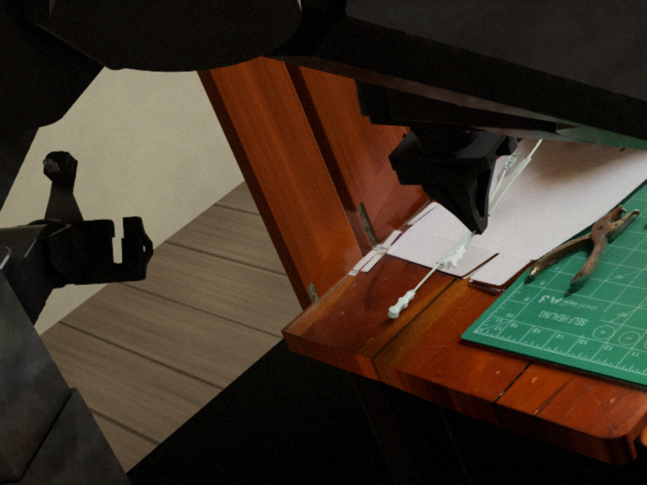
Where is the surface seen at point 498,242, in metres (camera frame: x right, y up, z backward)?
(0.176, 0.000, -1.250)

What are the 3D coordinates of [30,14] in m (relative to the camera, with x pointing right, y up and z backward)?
(-0.140, 0.109, -0.595)

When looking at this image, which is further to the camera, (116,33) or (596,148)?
(596,148)

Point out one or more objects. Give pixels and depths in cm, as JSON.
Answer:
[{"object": "paper slips", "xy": [370, 257], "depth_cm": 132.0}, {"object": "rusty hole punch pliers", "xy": [596, 237], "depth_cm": 117.5}, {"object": "white plastic strip", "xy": [393, 311], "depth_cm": 120.1}]

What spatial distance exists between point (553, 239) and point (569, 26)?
0.512 m

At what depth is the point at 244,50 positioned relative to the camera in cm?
63.8

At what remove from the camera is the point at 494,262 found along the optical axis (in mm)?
1220

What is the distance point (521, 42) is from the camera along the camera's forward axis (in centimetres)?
70.0

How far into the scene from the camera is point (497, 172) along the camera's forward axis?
1.375m

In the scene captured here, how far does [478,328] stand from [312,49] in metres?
0.549

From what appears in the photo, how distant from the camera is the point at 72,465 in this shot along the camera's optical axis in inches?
26.84

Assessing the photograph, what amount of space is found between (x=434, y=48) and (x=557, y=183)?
66.4 centimetres

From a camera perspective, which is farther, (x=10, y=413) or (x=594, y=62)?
(x=594, y=62)

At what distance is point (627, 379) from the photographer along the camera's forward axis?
3.307 feet

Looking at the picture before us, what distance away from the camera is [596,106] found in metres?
0.758

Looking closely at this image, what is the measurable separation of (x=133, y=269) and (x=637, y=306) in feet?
1.699

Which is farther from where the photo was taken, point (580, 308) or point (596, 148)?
point (596, 148)

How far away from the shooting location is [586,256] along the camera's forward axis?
1.176 m
